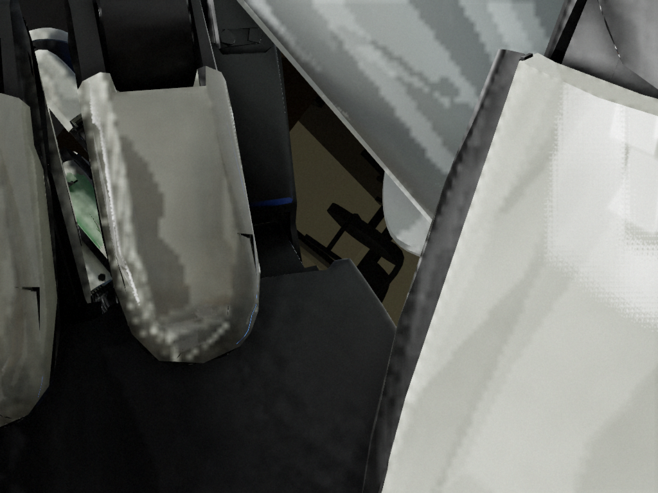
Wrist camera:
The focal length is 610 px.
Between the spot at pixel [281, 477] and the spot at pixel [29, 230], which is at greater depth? The spot at pixel [281, 477].
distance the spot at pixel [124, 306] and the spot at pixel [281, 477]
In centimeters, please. 3.4 centimetres.
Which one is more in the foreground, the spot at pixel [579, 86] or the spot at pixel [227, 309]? The spot at pixel [579, 86].
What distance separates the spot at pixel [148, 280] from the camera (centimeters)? 6.1 centimetres.
